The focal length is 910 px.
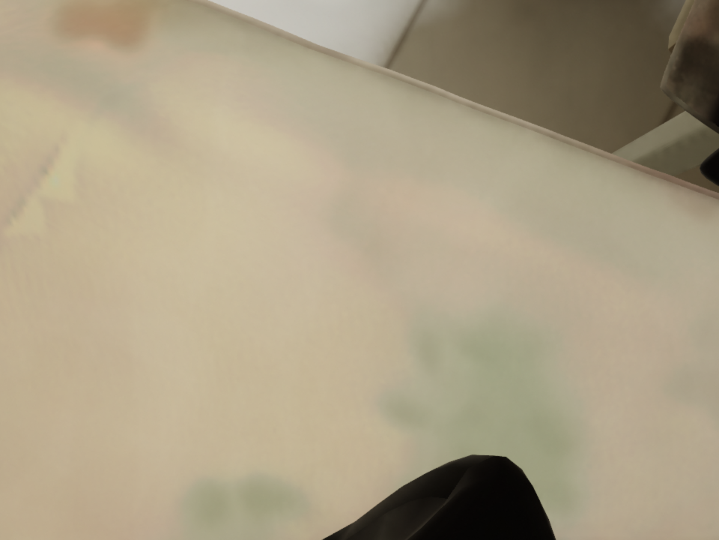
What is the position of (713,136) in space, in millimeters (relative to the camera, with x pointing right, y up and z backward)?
(259, 97, -668)

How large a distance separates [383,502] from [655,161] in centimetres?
78.0

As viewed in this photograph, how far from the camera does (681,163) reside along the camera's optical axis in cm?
76.2

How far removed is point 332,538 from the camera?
0.231ft

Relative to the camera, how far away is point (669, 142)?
73.8 centimetres

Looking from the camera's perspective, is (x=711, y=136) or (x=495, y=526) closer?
(x=495, y=526)

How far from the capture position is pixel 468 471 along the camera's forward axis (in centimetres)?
5.4

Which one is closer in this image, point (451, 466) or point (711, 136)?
point (451, 466)

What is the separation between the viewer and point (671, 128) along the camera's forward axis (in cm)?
75.4

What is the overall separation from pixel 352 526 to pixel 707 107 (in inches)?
15.32

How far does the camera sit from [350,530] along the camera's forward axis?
0.221 ft

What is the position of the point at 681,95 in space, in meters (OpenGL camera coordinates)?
(0.145, 0.079, -0.412)

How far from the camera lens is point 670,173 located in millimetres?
804

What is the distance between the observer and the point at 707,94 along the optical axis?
41.2 centimetres

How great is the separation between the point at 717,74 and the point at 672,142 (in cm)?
33.0

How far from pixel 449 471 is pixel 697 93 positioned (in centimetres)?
39.6

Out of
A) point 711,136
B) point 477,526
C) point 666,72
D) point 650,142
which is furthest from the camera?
point 650,142

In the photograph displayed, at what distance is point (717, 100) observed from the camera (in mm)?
412

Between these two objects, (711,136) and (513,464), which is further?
(711,136)

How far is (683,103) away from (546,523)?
1.294 feet

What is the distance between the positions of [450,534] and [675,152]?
748 mm

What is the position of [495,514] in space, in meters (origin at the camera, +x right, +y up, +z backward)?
(0.008, -0.013, -0.050)

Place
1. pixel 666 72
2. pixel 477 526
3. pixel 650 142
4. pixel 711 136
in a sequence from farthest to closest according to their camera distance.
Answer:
pixel 650 142 > pixel 711 136 > pixel 666 72 > pixel 477 526
